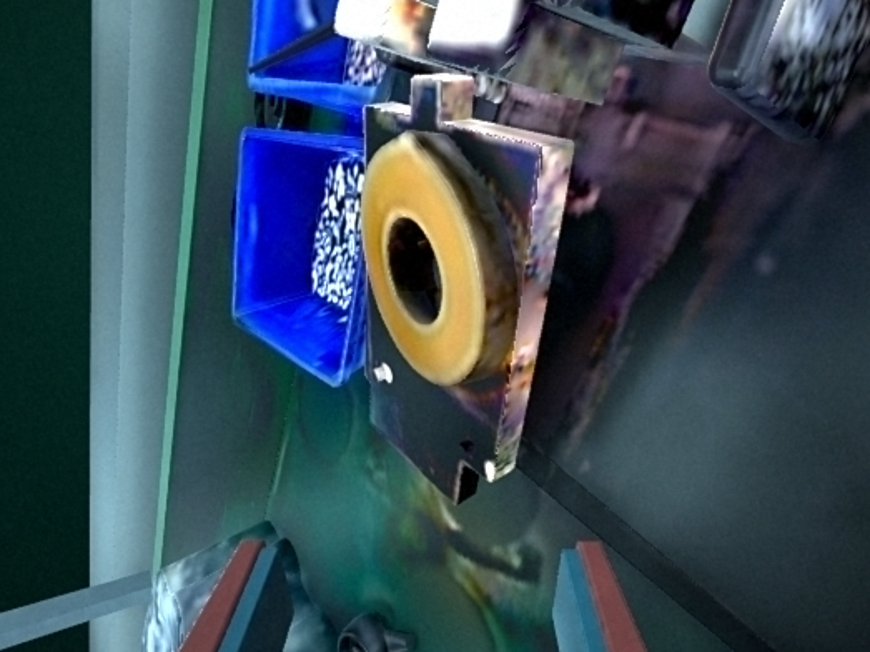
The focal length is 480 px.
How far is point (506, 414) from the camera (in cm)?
13.8
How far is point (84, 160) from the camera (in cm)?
133.5
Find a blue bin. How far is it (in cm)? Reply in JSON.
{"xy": [278, 280], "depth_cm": 33.3}
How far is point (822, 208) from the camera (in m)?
0.12
